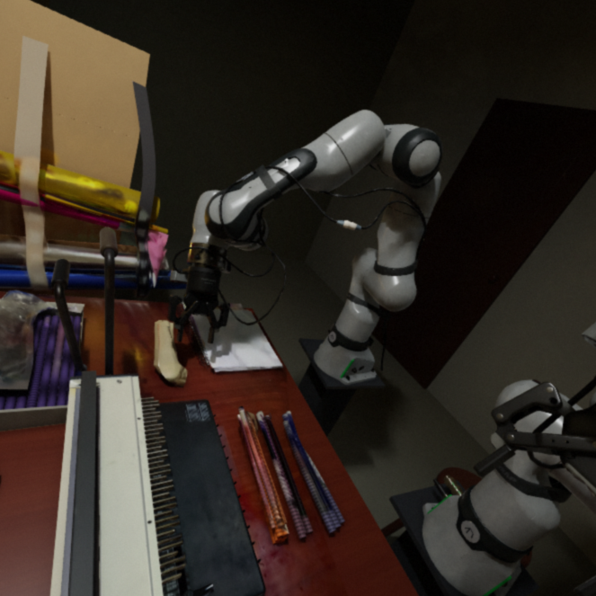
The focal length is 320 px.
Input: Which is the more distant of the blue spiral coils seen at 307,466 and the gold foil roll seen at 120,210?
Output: gold foil roll
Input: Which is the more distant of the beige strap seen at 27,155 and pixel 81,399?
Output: beige strap seen at 27,155
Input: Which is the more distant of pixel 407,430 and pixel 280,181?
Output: pixel 407,430
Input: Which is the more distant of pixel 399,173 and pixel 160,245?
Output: pixel 160,245
